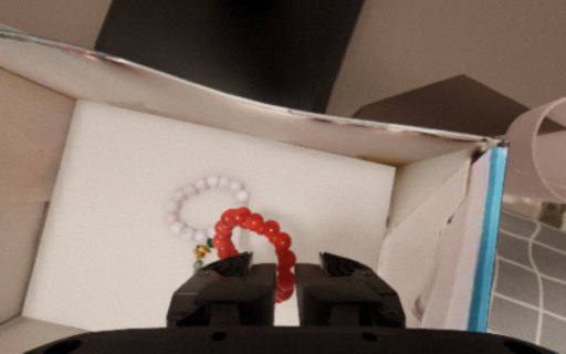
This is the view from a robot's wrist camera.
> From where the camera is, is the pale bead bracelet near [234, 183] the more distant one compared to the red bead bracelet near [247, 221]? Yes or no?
Yes
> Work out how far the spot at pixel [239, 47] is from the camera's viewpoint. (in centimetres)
55.3
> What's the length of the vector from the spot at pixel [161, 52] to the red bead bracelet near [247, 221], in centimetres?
57.0
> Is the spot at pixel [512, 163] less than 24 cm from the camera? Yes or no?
No
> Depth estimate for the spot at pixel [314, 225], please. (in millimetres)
237
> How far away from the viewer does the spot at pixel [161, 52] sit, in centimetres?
54.9
